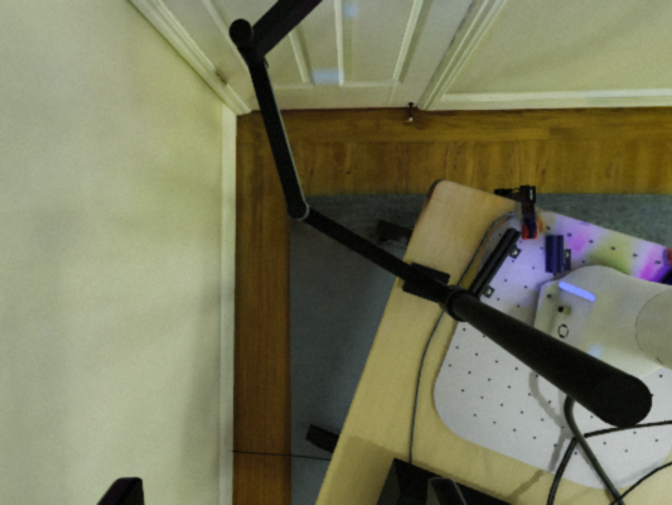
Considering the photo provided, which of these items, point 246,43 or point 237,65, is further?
point 237,65

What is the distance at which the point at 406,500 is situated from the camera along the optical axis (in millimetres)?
526

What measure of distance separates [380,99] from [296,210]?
1.156 m

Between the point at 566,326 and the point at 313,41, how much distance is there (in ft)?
3.253

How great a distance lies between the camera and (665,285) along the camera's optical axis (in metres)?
0.442

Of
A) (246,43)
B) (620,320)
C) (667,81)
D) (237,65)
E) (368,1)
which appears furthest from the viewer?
(667,81)

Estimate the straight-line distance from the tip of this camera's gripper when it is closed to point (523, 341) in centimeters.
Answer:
20.7

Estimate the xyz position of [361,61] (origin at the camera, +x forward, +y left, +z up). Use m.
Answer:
(1.025, -0.079, 0.665)

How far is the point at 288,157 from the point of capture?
36.7cm

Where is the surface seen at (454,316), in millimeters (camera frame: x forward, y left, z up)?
(386, -148, -81)

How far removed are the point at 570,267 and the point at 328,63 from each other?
95.4cm

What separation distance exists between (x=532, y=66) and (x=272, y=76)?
92.7 cm

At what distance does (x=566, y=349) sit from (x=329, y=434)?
4.819 feet

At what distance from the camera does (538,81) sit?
1.175m

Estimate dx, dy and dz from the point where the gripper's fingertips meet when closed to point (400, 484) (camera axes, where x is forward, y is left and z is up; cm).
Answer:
(44.6, -13.0, -34.8)

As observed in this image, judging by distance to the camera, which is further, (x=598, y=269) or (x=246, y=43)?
(x=598, y=269)

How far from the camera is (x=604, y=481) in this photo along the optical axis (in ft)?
1.909

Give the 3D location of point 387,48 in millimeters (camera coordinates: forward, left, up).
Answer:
(959, -159, 658)

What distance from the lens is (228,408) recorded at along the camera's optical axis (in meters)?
1.463

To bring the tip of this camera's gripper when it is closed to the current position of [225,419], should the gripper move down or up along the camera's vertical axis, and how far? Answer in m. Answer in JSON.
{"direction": "down", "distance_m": 0.754}

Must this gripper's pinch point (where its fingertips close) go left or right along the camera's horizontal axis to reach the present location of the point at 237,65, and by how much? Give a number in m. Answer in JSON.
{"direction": "left", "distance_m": 0.346}

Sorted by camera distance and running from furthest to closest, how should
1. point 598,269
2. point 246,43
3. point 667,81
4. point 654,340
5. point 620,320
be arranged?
point 667,81 → point 598,269 → point 620,320 → point 654,340 → point 246,43

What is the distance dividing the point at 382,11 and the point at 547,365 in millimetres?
939

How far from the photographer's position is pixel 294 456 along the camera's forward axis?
1.510 metres

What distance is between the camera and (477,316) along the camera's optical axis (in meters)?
0.314

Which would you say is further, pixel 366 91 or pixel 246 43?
pixel 366 91

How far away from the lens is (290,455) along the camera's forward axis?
1.514 m
